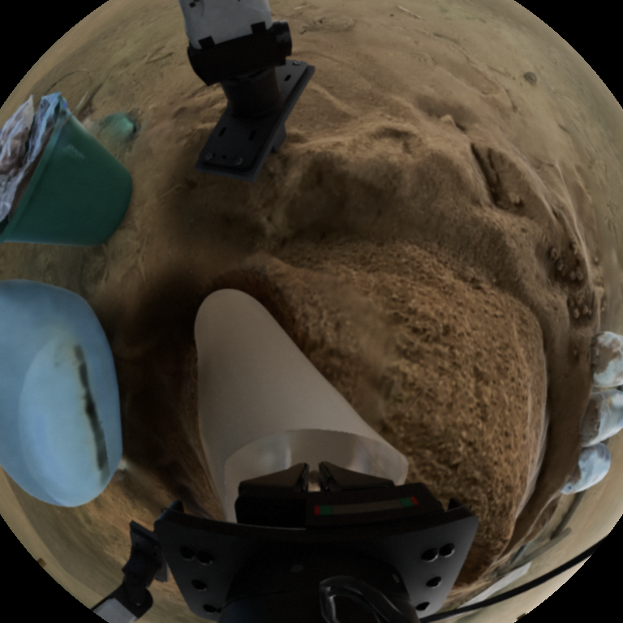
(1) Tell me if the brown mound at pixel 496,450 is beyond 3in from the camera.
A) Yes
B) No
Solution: A
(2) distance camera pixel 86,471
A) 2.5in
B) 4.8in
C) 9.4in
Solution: C
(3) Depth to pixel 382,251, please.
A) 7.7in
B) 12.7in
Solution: B
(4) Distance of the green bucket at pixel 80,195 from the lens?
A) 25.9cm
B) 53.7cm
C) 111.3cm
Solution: A
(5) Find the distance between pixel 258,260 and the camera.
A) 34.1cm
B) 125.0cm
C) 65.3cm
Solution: A
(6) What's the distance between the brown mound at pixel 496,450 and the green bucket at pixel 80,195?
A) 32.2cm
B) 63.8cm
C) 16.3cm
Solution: B
